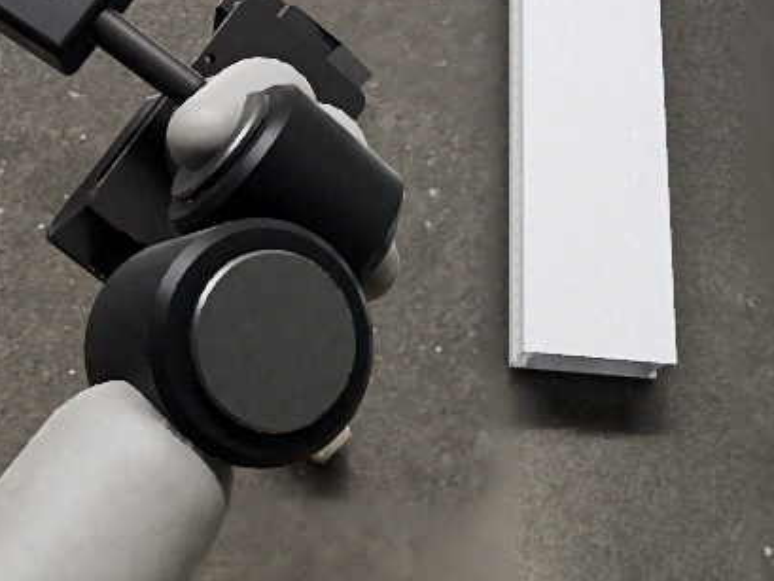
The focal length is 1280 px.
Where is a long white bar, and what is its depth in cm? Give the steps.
Location: (559, 176)
Edge pixels: (509, 108), (664, 108)
Span in pixels = 664 - 509 = 155 px
Actual span ≈ 9.1 cm
Distance from the camera = focal length × actual span / span in pixels = 1280 × 9.1 / 155 = 75.1 cm
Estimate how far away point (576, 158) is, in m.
0.74
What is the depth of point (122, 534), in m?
0.30
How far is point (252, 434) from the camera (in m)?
0.32
